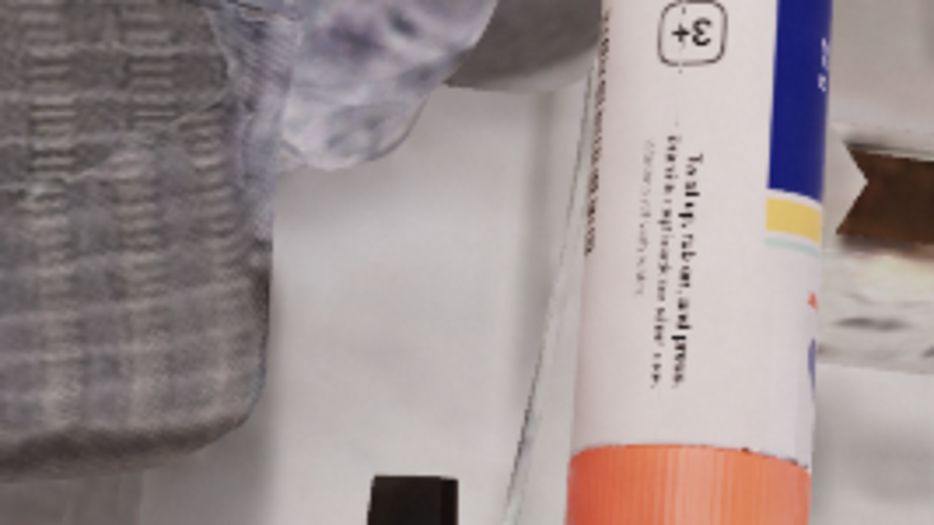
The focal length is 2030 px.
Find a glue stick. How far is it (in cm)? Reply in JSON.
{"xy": [687, 106], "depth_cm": 22.0}
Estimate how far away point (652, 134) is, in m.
0.221
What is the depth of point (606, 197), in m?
0.224
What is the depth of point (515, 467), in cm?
214.6
